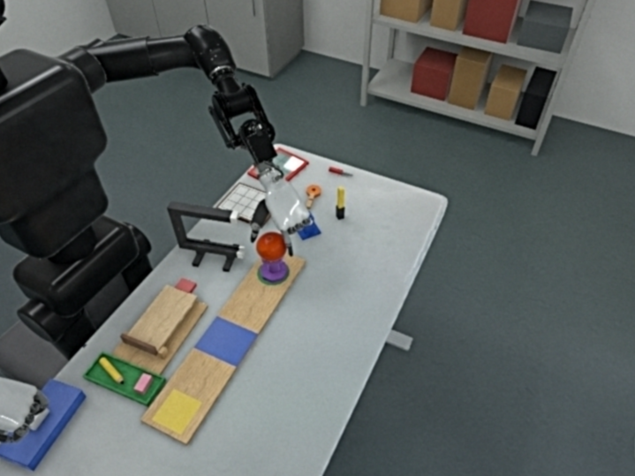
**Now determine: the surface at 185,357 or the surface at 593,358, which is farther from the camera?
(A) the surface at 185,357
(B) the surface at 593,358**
B

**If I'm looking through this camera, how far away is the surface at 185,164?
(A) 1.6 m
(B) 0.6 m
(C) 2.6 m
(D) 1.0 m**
C

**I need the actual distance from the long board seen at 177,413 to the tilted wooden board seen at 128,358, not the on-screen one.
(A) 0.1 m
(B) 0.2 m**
B

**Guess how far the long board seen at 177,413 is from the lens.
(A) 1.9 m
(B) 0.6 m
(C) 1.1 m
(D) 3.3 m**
C

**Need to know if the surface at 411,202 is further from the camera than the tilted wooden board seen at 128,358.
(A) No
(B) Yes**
B

